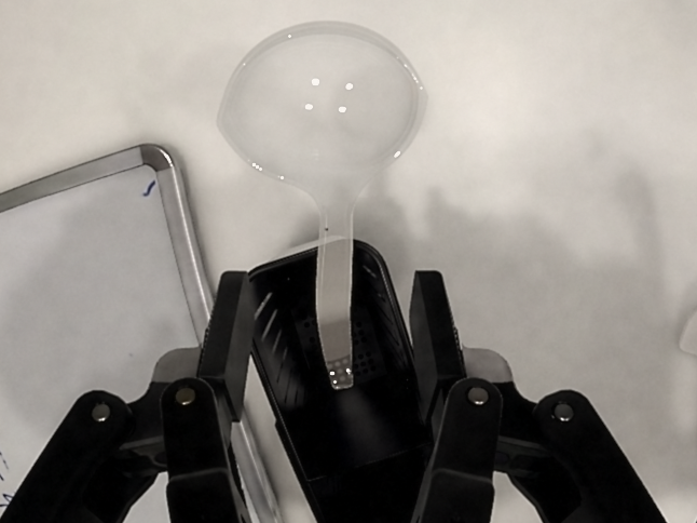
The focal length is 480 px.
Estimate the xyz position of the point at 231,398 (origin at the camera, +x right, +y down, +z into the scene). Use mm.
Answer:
(-27, 32, 108)

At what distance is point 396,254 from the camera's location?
11.80 inches

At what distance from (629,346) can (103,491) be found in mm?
344

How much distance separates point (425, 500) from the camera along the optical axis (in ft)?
0.249

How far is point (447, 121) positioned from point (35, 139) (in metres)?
0.288

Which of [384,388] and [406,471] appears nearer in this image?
[384,388]

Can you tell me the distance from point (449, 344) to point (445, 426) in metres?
0.024

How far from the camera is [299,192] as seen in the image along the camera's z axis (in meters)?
0.294

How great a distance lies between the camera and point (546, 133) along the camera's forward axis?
0.295 m

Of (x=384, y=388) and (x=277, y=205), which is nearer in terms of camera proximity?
(x=384, y=388)

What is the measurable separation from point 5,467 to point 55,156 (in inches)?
10.00

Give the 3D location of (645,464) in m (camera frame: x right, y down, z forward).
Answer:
(0.248, 0.172, 0.324)

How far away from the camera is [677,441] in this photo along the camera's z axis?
0.324 meters

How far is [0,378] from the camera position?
0.288 meters

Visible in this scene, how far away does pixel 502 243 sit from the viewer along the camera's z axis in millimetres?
301

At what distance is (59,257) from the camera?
0.920ft

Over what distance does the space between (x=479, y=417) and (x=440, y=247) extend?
215 millimetres

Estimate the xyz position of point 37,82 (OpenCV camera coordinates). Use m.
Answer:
(-0.227, -0.127, 0.279)

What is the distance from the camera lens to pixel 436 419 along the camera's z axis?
0.108 metres

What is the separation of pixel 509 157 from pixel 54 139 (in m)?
0.313
